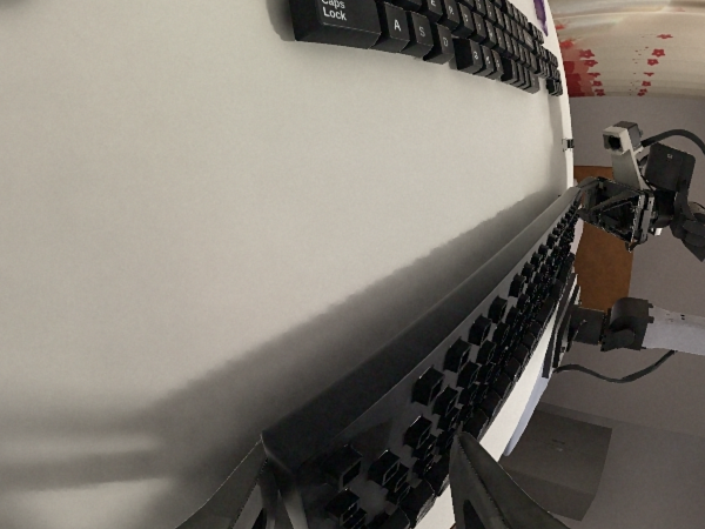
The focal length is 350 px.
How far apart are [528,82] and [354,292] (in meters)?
0.23

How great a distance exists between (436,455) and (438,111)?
0.17 m

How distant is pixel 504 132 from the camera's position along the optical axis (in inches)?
8.52

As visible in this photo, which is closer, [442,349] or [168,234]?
[168,234]

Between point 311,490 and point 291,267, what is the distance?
59 mm

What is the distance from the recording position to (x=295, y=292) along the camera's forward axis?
0.10m

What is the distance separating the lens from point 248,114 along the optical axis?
3.18 inches

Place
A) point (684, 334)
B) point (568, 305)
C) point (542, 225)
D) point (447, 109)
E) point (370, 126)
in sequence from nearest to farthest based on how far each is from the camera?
point (370, 126) → point (447, 109) → point (542, 225) → point (684, 334) → point (568, 305)

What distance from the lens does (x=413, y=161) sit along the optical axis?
13.5 centimetres

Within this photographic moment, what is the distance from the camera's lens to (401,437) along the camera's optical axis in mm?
105

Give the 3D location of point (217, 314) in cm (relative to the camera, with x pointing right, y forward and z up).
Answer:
(-3.3, 8.1, -1.2)

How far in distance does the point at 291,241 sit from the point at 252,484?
6.4cm

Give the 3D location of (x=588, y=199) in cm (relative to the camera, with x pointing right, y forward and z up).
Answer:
(31.5, 39.2, 8.8)

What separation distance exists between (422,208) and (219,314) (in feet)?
0.31

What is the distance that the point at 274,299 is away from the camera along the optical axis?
9.4 cm

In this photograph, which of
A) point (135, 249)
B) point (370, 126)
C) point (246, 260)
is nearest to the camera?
point (135, 249)

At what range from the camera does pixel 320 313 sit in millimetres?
107

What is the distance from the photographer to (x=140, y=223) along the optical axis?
0.07 meters

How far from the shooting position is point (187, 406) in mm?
76

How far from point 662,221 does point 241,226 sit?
1.784 feet

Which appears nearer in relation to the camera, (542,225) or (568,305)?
(542,225)

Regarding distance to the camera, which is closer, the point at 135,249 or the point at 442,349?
the point at 135,249

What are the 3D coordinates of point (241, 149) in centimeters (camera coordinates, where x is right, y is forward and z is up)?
(-2.7, 8.1, 2.8)
